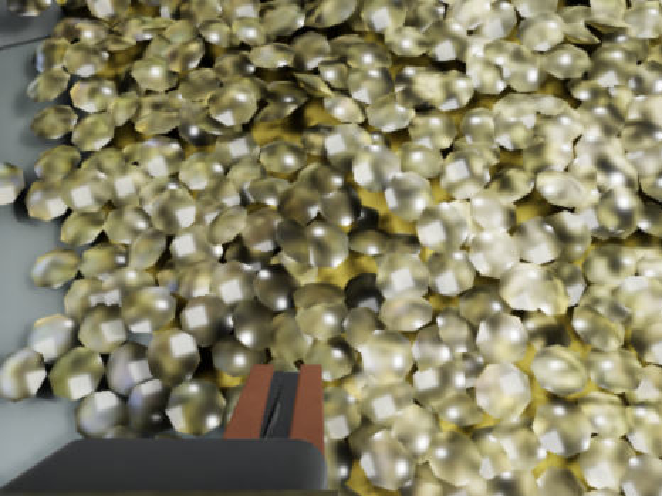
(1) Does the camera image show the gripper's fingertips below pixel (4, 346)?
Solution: Yes.
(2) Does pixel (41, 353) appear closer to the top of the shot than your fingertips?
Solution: Yes.
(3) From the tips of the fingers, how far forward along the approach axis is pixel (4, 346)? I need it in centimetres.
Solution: 3.0 centimetres.
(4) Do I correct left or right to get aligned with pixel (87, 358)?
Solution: Left.
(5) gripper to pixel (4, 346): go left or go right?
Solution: Left.
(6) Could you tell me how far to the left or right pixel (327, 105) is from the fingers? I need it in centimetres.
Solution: Right: 0.6 centimetres.
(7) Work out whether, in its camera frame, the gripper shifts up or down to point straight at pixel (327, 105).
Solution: Up.
